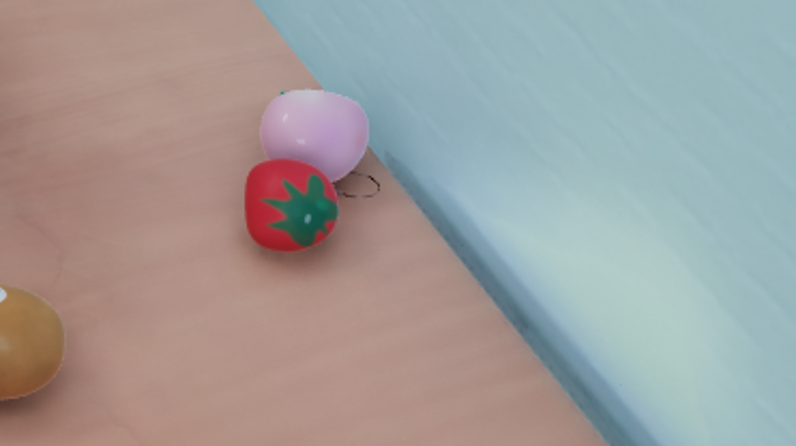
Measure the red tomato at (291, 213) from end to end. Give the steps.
Physical size ~ 5.1 cm
Edge pixels: (291, 159), (291, 253)
Size in the image = 253 - 159 = 94 px
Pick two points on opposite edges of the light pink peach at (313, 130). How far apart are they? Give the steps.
Physical size ~ 6.1 cm
Edge pixels: (263, 113), (364, 148)
Size in the image = sqrt((364 - 263)**2 + (148 - 113)**2) = 107 px
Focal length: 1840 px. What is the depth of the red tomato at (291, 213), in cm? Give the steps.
Distance = focal length * physical size / size in the image = 1840 * 5.1 / 94 = 99.8 cm
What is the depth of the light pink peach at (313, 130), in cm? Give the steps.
Distance = focal length * physical size / size in the image = 1840 * 6.1 / 107 = 104.9 cm
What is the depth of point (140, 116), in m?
1.087
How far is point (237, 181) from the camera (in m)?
1.059
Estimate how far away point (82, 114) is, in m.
1.079
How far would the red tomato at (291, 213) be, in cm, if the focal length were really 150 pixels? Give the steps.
Distance = focal length * physical size / size in the image = 150 * 5.1 / 94 = 8.1 cm
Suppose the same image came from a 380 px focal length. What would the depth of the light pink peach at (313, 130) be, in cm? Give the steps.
Distance = focal length * physical size / size in the image = 380 * 6.1 / 107 = 21.7 cm
